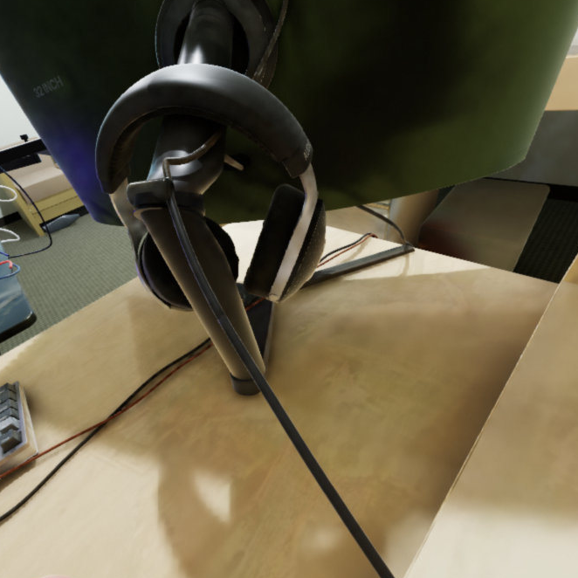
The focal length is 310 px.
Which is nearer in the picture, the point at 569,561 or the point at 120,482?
the point at 569,561

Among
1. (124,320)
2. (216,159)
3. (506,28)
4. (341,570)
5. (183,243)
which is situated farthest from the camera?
(124,320)

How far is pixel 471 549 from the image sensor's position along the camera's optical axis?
0.25 m

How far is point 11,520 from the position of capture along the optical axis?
256mm

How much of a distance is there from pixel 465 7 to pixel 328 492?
1.325ft

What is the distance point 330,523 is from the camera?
0.877ft

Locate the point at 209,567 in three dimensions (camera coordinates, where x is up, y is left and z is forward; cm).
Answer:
(-23.1, 6.9, 23.9)

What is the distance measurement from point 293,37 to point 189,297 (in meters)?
0.27

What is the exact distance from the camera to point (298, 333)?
0.44 m

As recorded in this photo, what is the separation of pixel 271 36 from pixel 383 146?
0.568 feet

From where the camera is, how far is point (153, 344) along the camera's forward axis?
43.6 cm

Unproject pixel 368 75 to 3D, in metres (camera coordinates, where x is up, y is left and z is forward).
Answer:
(0.212, -0.071, 0.329)

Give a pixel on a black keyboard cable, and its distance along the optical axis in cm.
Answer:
(51, 472), 28.8 cm

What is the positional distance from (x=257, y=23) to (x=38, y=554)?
20.73 inches

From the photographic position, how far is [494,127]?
0.41 meters

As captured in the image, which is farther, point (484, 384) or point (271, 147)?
point (484, 384)

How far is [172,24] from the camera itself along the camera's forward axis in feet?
0.90

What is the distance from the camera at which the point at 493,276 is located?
0.51 m
